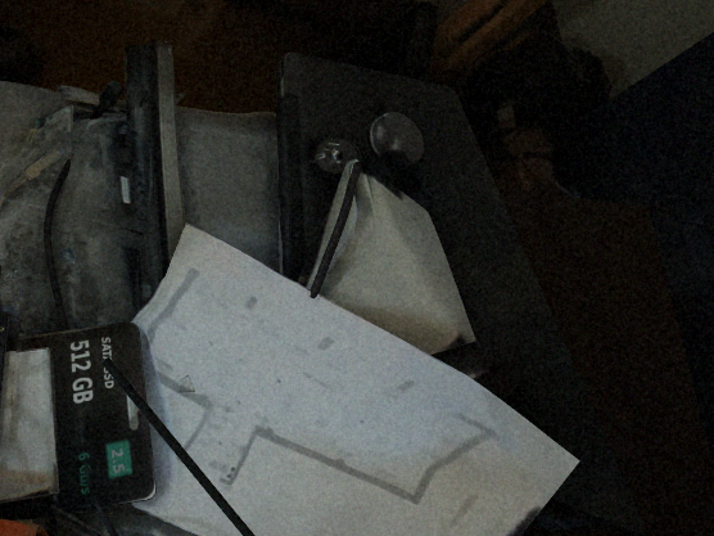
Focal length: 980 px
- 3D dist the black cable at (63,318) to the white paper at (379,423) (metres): 0.238
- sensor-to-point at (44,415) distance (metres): 0.663
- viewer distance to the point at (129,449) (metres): 0.658
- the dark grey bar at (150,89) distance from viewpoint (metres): 0.790
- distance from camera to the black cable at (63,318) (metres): 0.696
